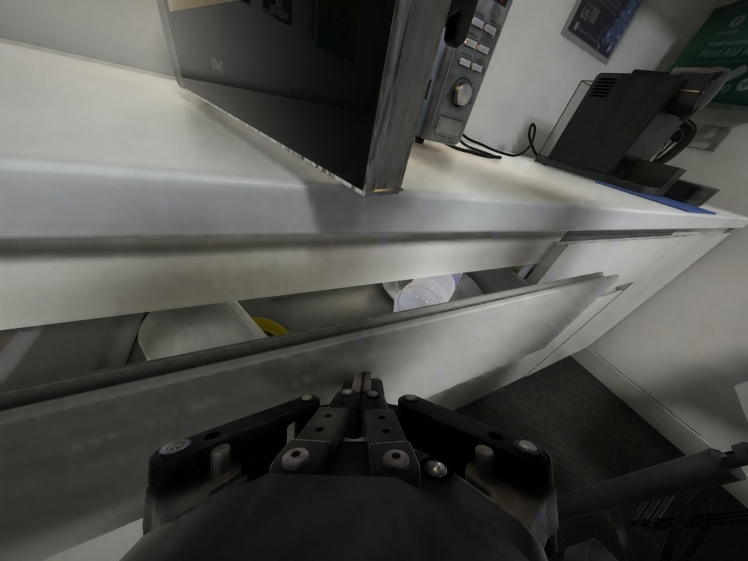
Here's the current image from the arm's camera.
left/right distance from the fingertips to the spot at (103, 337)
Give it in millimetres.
258 mm left, roughly.
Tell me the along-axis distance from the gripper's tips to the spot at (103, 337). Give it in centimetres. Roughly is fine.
Looks like 6 cm.
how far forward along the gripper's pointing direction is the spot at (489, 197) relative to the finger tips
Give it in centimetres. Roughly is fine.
Close to 4 cm.
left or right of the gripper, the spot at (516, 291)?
I'm going with right.
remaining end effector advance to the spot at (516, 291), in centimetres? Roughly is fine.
Something like 6 cm.
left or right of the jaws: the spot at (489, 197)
I'd say right.
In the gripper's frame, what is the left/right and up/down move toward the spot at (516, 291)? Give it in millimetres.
It's 145 mm right and 68 mm up.
